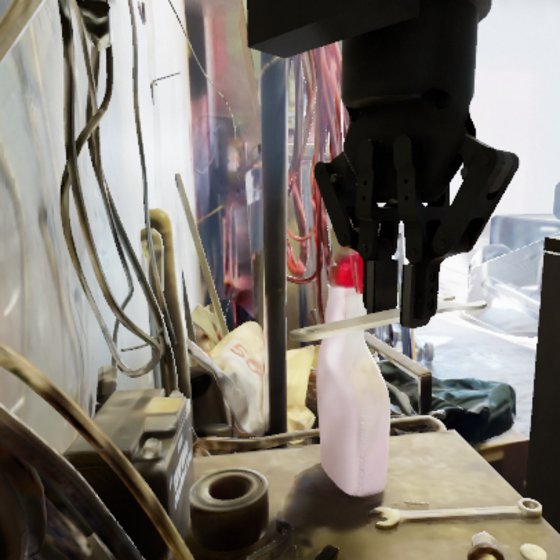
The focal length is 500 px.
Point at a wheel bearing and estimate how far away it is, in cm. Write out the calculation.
Position in the image: (231, 523)
Edges: (228, 468), (228, 551)
Apparent size = 551 − 468 = 83 px
True size ≈ 6.9 cm
Distance = focal length × true size ÷ apparent size = 500 × 6.9 ÷ 83 = 41.6 cm
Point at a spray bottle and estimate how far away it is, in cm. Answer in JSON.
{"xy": [348, 368], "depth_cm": 45.6}
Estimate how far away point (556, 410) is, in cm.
69.8
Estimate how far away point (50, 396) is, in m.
0.204
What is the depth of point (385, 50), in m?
0.248
